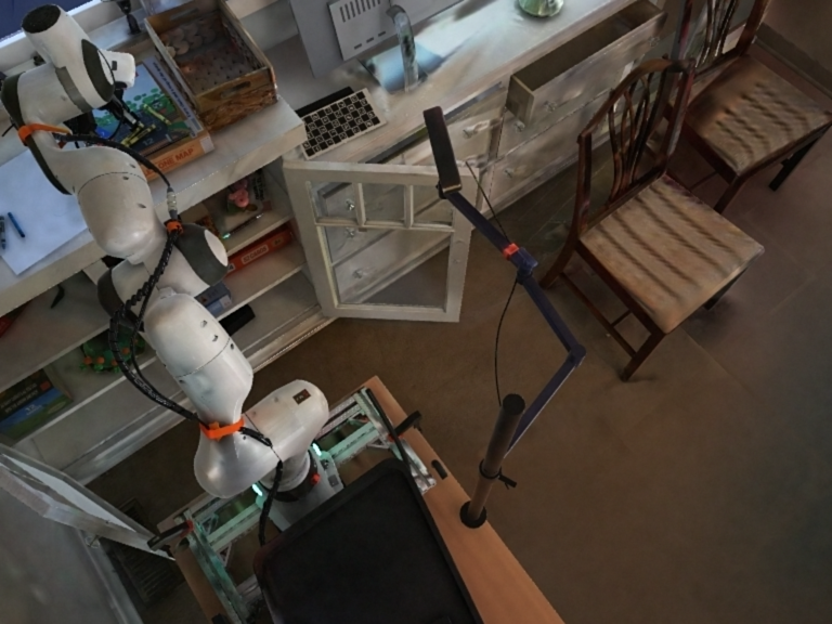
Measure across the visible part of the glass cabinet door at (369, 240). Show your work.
Real size ≈ 49.3 cm
Opposite edges: (302, 238), (468, 245)
Apparent size = √((468 − 302)² + (245 − 238)²) = 166 px
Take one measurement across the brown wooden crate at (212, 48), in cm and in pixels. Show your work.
Real size ≈ 31.8 cm
Opposite edges: (178, 5), (250, 114)
Apparent size = √((250 − 178)² + (114 − 5)²) = 131 px
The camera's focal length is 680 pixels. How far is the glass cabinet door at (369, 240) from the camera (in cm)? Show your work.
Distance = focal length × real size ÷ apparent size = 680 × 49.3 ÷ 166 = 202.0 cm
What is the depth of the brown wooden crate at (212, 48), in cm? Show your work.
Distance = focal length × real size ÷ apparent size = 680 × 31.8 ÷ 131 = 165.1 cm
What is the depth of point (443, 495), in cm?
152.0
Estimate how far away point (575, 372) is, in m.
2.520
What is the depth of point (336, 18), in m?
1.748
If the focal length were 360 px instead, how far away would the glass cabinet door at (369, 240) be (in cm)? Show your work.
Distance = focal length × real size ÷ apparent size = 360 × 49.3 ÷ 166 = 106.9 cm
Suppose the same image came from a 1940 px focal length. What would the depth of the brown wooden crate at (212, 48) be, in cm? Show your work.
Distance = focal length × real size ÷ apparent size = 1940 × 31.8 ÷ 131 = 470.9 cm
